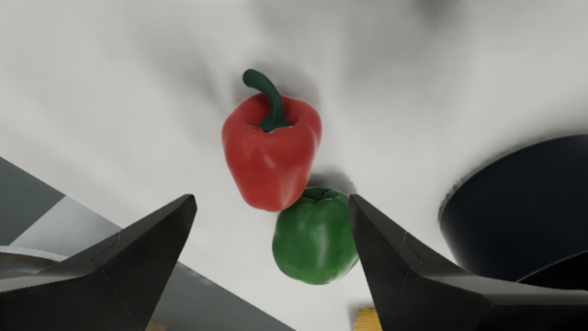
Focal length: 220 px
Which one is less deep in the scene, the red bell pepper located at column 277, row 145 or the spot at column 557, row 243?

The red bell pepper located at column 277, row 145

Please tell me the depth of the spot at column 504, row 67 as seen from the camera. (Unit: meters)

0.145m

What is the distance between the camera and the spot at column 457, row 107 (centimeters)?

16.2cm

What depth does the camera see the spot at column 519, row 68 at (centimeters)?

14.6cm

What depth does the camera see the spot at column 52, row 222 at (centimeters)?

38.2cm

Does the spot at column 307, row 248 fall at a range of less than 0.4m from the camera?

Yes

